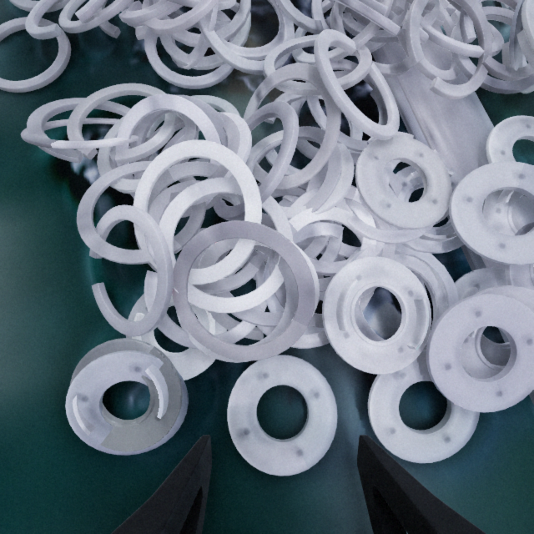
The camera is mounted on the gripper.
teleop check: sideways distance from claw to the spot at pixel (365, 200)? Answer in mm. Tell me briefly. Something like 35 mm to the right.
What would it take, sideways and vertically, for the arm to point at the spot at pixel (251, 175)? Answer in mm. Tell me briefly. Shift 12 mm to the left and 100 mm up.
Euclidean distance, fingertips → the disc at (244, 400)? Answer in mm. Tell me briefly. I estimate 23 mm.
State the lateral offset of the ring at (199, 330) with respect to the gripper tips. Answer in mm. Tell me briefly. 32 mm to the left or so.
Gripper needs to go left or right to reach the spot at pixel (454, 408)? Tell me briefly. Right, that's it.
Tell me how much farther the gripper must advance to line up with the spot at pixel (365, 200). Answer in mm. Tell me briefly. Looks like 34 mm.
